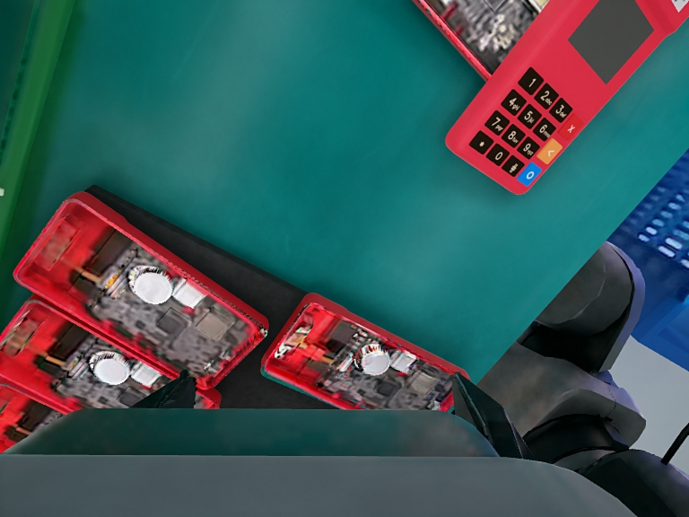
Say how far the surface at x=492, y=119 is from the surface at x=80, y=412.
approx 21.1 centimeters
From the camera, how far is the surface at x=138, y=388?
Depth: 28.4 centimeters.
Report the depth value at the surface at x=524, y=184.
It's about 24.4 centimeters away.
